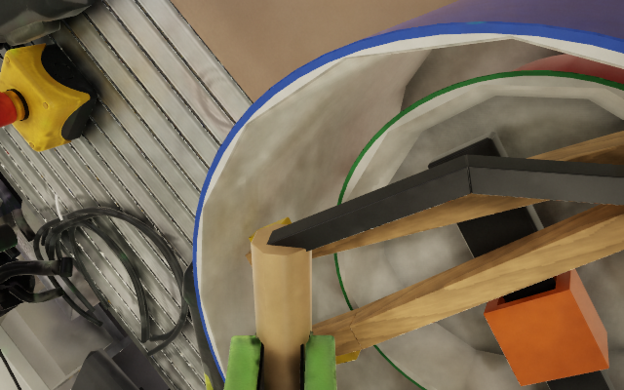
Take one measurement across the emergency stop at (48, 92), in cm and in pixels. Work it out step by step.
Real span ≈ 10.1 cm
Edges: (48, 44), (48, 149)
Span in pixels = 149 - 44 = 105 px
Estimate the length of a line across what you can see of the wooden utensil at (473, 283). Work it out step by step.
Real span ≈ 1.2 cm
Edges: (465, 262), (482, 304)
Span in pixels = √((482 - 465)² + (304 - 262)²) = 45 px
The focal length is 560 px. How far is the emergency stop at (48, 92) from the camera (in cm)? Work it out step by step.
Distance = focal length · real span / span in pixels = 560 · 10.1 / 105 = 53.9 cm
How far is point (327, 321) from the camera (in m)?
0.168
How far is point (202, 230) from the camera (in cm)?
14.5
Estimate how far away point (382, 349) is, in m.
0.171
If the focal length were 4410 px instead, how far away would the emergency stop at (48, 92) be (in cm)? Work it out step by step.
Distance = focal length · real span / span in pixels = 4410 · 10.1 / 105 = 424.2 cm
